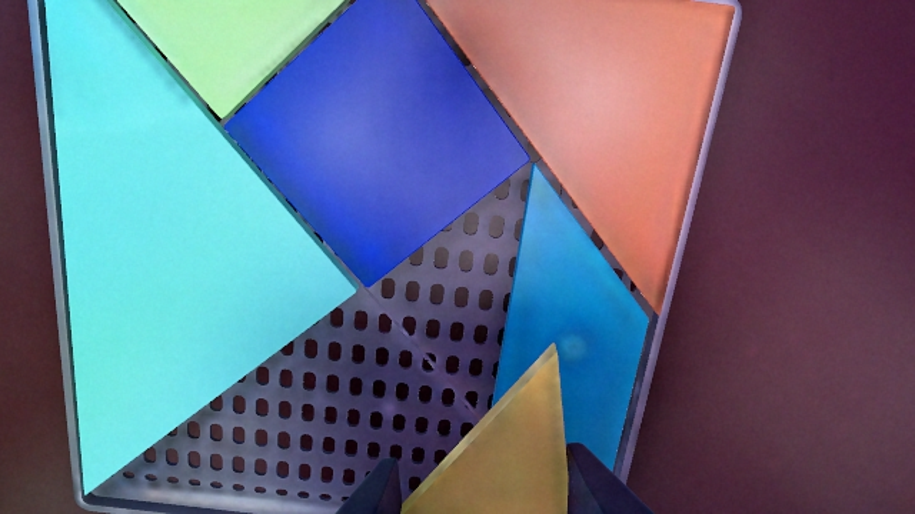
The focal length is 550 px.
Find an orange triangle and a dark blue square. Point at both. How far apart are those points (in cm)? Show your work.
Orange triangle: pixel (586, 79), depth ≈ 11.7 cm
Dark blue square: pixel (356, 119), depth ≈ 12.0 cm
Difference in the image plane ≈ 5.0 cm
Depth difference = 12.0 - 11.7 = 0.3 cm
Total distance = √(difference in the image plane² + depth difference²) = √(5.0² + 0.3²) = 5.0 cm
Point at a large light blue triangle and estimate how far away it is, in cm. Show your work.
Pixel: (162, 219)
Edge pixels: (64, 247), (308, 228)
Span in the image = √((308 - 64)² + (247 - 228)²) = 245 px
True span ≈ 5.8 cm
Depth = focal length × true span / span in the image = 550 × 5.8 / 245 = 13.0 cm
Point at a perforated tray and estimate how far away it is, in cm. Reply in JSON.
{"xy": [123, 490], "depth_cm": 15.3}
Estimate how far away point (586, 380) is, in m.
0.137
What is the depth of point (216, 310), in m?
0.133
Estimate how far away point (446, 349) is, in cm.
13.9
